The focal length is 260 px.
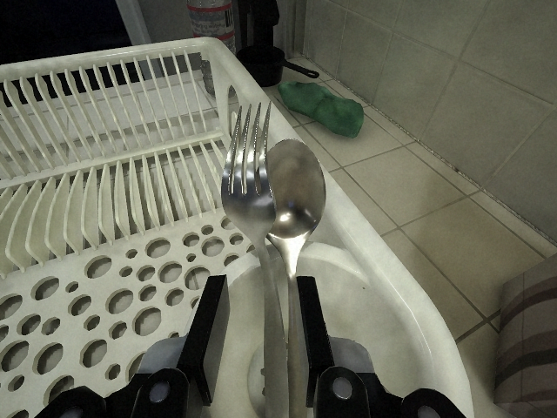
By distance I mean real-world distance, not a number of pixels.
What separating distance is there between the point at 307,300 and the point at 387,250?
7.3 centimetres

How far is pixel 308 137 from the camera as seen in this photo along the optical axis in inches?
15.79

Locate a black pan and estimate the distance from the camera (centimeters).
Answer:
[269, 57], 52.6 centimeters

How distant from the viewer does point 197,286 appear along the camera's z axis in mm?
252

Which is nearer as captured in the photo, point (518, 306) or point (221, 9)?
point (518, 306)

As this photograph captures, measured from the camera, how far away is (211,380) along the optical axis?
0.268 feet

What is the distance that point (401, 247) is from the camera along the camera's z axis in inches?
11.02

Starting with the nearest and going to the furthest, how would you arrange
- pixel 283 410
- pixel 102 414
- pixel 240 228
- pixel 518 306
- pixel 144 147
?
1. pixel 102 414
2. pixel 240 228
3. pixel 283 410
4. pixel 518 306
5. pixel 144 147

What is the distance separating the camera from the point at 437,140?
14.52 inches

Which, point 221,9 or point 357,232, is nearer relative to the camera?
point 357,232

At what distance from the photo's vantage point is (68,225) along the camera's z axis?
25.0cm

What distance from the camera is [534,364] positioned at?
0.578ft

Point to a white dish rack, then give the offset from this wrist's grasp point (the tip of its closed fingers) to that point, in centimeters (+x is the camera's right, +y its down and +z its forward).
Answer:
(50, 230), offset (-20.6, -1.4, 13.7)

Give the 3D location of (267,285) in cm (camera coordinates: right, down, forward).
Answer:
(-0.6, 4.3, 14.9)

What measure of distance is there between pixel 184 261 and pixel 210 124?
0.813 ft

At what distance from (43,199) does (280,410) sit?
30.8 centimetres

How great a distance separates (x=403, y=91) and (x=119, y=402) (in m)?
0.453

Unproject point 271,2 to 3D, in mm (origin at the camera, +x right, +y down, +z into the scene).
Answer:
(-12, -388, 497)

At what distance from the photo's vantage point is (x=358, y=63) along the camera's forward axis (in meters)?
0.453

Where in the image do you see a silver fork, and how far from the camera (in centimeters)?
(252,220), 12.8 centimeters
